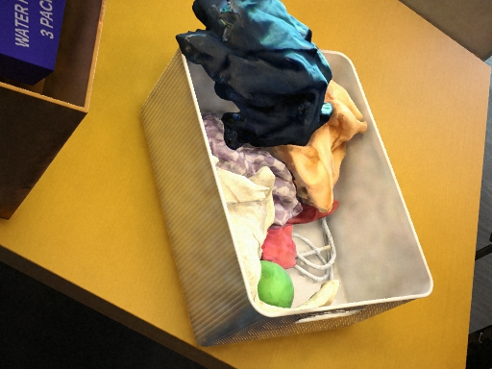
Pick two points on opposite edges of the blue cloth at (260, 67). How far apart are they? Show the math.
True size ≈ 15.1 cm
Edges: (215, 90), (313, 42)
Size in the image = √((313 - 215)² + (90 - 42)²) = 109 px
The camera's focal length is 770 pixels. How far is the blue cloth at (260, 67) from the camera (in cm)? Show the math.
Distance from the camera = focal length · true size / size in the image = 770 · 15.1 / 109 = 106.7 cm
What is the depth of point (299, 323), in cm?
98.0
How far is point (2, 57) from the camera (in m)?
0.766
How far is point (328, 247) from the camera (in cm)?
114.1
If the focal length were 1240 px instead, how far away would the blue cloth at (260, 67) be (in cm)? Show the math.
Distance from the camera = focal length · true size / size in the image = 1240 · 15.1 / 109 = 171.8 cm
